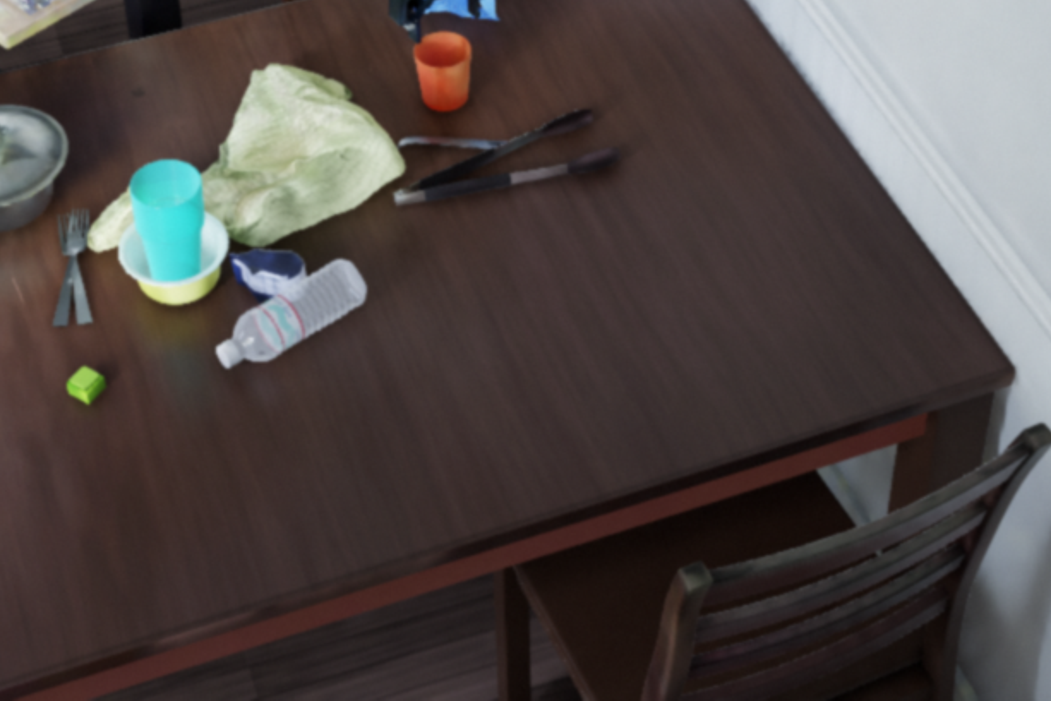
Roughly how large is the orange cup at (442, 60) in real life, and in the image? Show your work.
Real size: about 10.6 cm
Opposite edges: (442, 32), (442, 110)
Apparent size = 110 - 32 = 78 px
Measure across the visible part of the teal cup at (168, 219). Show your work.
Real size: about 8.6 cm
Opposite edges: (133, 223), (205, 216)
Apparent size = sqrt((205 - 133)^2 + (223 - 216)^2) = 72 px
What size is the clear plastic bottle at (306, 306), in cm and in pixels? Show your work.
Real size: about 17.5 cm
Opposite edges: (236, 349), (359, 274)
Apparent size = sqrt((359 - 236)^2 + (349 - 274)^2) = 144 px
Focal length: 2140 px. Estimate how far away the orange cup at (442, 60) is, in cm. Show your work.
Distance from the camera = focal length * real size / apparent size = 2140 * 10.6 / 78 = 290.8 cm
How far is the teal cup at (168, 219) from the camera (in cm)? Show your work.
Distance from the camera = focal length * real size / apparent size = 2140 * 8.6 / 72 = 255.6 cm
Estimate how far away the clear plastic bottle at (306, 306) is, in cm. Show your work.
Distance from the camera = focal length * real size / apparent size = 2140 * 17.5 / 144 = 260.1 cm
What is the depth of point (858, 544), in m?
2.122
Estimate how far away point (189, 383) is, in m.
2.548
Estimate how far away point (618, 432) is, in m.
2.454
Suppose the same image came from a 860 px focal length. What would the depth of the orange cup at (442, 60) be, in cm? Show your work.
Distance from the camera = focal length * real size / apparent size = 860 * 10.6 / 78 = 116.9 cm
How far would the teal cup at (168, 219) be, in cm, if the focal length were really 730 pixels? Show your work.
Distance from the camera = focal length * real size / apparent size = 730 * 8.6 / 72 = 87.2 cm
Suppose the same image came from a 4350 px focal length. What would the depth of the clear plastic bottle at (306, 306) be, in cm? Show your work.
Distance from the camera = focal length * real size / apparent size = 4350 * 17.5 / 144 = 528.6 cm
